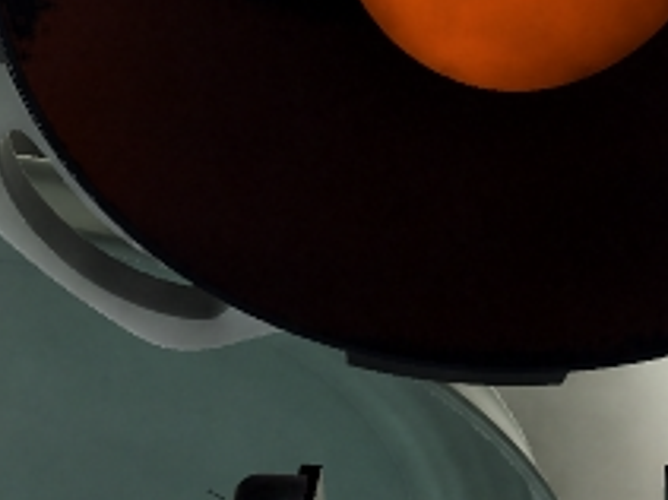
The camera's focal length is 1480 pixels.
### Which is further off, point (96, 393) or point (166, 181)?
Point (96, 393).

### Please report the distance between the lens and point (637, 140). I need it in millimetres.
217 mm.

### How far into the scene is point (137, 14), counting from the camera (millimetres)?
197 mm.

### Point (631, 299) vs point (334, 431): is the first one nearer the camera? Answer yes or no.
Yes.

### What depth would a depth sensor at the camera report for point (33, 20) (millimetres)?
169 mm.

